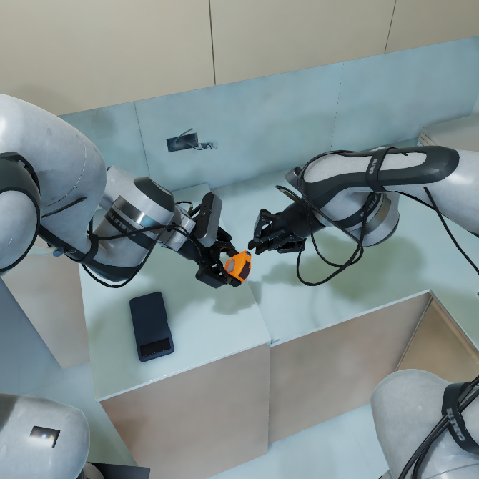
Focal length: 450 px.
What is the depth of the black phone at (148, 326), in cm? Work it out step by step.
True size ≈ 7.8 cm
Opposite edges: (133, 330), (167, 322)
Size in the image = √((167 - 133)² + (330 - 322)²) = 35 px
Distance = focal length × true size / size in the image = 450 × 7.8 / 35 = 100.3 cm
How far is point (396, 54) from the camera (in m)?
1.338
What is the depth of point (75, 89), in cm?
73.6
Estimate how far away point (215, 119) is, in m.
1.265
